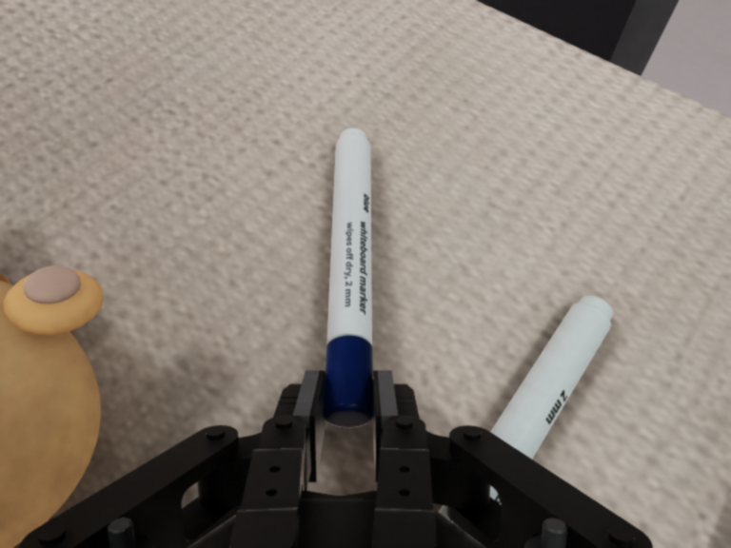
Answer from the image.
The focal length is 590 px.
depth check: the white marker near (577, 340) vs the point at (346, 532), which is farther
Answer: the white marker near (577, 340)
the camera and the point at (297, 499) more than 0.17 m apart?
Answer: no
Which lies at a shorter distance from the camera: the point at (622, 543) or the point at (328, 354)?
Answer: the point at (622, 543)
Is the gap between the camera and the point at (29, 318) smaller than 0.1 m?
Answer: no
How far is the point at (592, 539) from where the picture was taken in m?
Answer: 0.122 m
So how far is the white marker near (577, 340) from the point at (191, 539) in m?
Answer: 0.151 m
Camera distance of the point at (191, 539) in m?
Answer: 0.150 m
